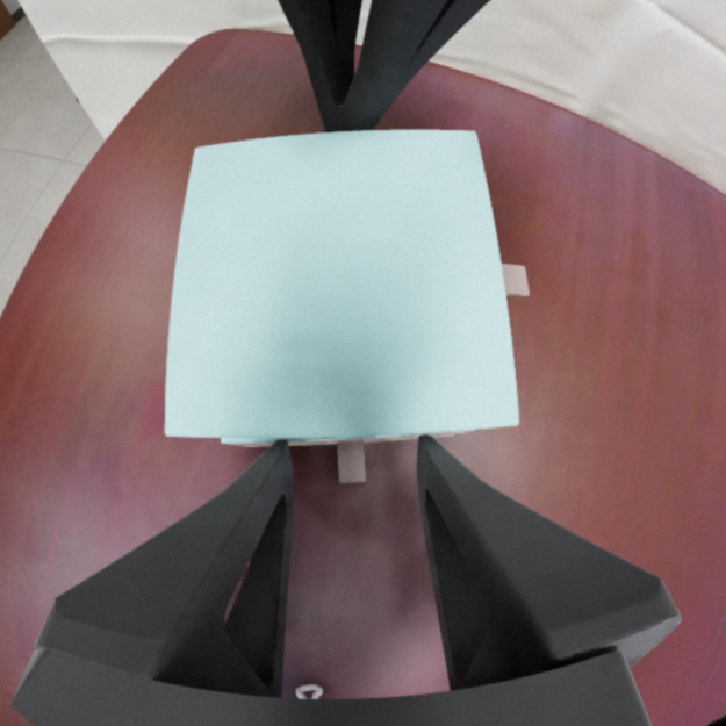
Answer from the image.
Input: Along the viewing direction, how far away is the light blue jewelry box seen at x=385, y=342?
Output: I'd estimate 4.2 inches.
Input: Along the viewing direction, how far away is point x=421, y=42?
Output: I'd estimate 3.5 inches.
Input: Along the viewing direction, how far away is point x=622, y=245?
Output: I'd estimate 8.0 inches.
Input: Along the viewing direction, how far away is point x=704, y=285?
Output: I'd estimate 7.8 inches.
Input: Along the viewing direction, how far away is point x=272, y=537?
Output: I'd estimate 3.7 inches.
